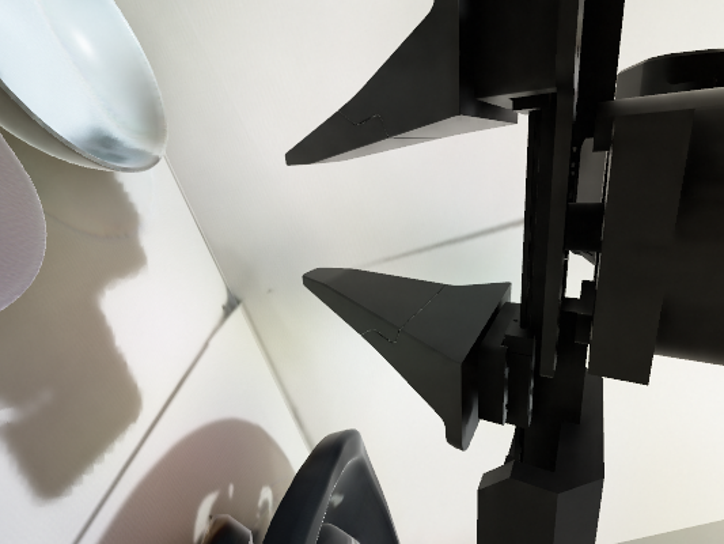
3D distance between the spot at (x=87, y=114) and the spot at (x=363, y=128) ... 23.0 cm
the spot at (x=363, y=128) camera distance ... 9.1 cm
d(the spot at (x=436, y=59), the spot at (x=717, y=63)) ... 9.5 cm
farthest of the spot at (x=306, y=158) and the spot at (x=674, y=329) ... the spot at (x=306, y=158)
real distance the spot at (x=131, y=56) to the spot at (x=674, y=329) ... 31.9 cm
